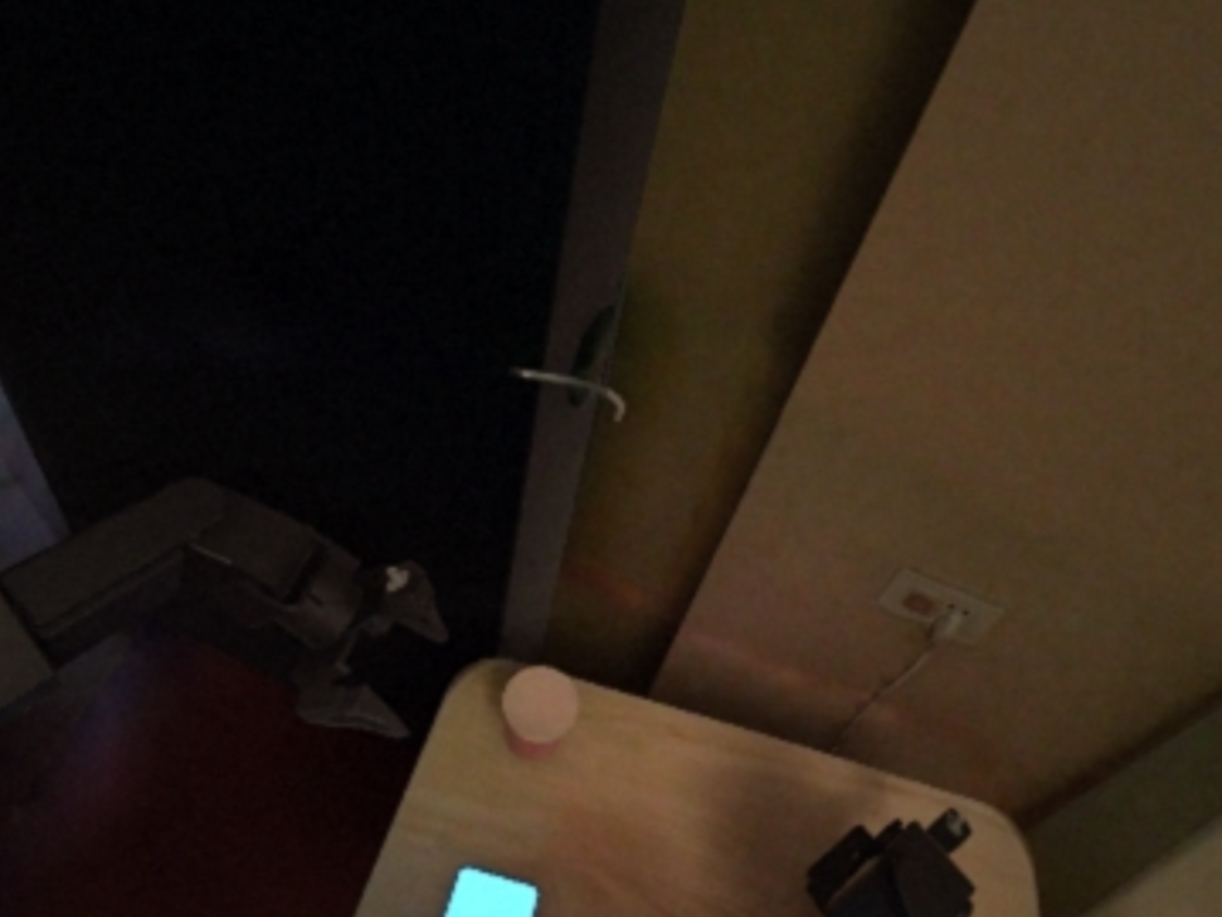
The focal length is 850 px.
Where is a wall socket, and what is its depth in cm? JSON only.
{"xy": [941, 609], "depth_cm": 93.7}
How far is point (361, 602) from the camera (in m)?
0.686
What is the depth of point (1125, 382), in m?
0.695
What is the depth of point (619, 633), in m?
1.403
